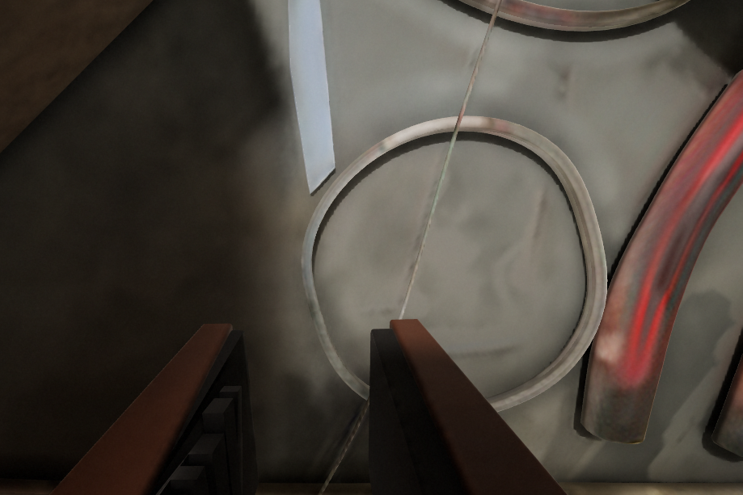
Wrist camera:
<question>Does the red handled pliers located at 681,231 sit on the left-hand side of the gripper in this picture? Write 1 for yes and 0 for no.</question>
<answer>0</answer>
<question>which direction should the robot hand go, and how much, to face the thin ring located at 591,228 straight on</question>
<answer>The end effector points straight at the thin ring located at 591,228 after shifting 8.1 cm to the right and 1.7 cm up.</answer>
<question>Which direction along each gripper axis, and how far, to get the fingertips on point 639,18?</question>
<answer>The fingertips will meet point 639,18 after a gripper-frame move of 9.1 cm to the right, 7.4 cm up and 7.5 cm forward.</answer>
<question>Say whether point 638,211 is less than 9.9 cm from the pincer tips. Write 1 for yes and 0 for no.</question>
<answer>0</answer>
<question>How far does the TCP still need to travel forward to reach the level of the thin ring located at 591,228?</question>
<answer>Moving straight along its axis, the tool tip reaches the level of the thin ring located at 591,228 after 6.3 cm.</answer>
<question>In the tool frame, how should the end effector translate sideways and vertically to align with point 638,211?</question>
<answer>The sideways and vertical offset from the gripper's axis to point 638,211 is 10.0 cm to the right and 2.1 cm up.</answer>
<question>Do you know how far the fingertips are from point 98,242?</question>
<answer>Point 98,242 sits 9.7 cm from the gripper's fingertips.</answer>
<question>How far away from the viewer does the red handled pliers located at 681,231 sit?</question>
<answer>The z-distance from the camera to the red handled pliers located at 681,231 is 11.4 cm.</answer>
